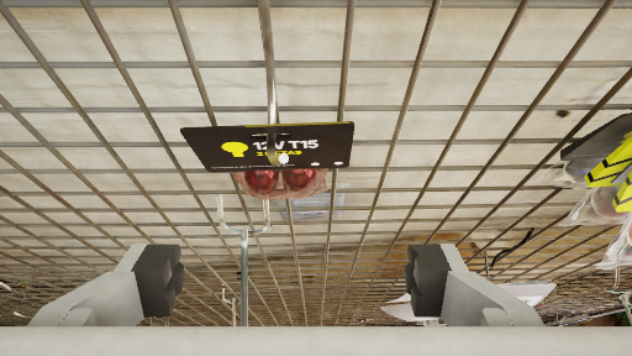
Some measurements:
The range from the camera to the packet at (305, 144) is 154 millimetres.
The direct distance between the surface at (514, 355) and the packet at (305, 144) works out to 94 millimetres.
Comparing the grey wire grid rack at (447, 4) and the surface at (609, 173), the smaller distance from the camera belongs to the grey wire grid rack at (447, 4).
